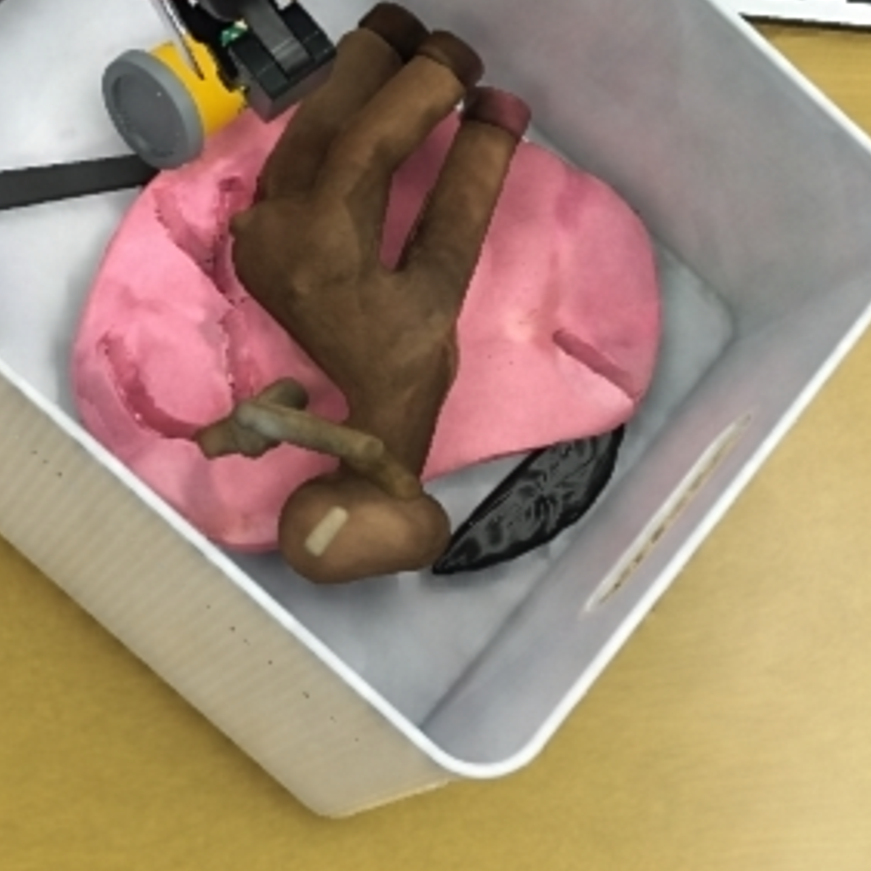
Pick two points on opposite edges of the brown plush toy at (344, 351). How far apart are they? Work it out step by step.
True size ≈ 22.3 cm
Endpoints: (302, 573), (409, 12)
Size in pixels = sqrt((409 - 302)^2 + (573 - 12)^2) = 571 px
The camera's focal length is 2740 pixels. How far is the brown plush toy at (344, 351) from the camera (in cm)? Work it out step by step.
Depth = focal length * true size / size in pixels = 2740 * 22.3 / 571 = 107.0 cm
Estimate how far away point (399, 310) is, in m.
1.02
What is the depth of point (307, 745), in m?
0.96
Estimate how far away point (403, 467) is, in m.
1.02
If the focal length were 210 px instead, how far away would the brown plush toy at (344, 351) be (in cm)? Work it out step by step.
Depth = focal length * true size / size in pixels = 210 * 22.3 / 571 = 8.2 cm
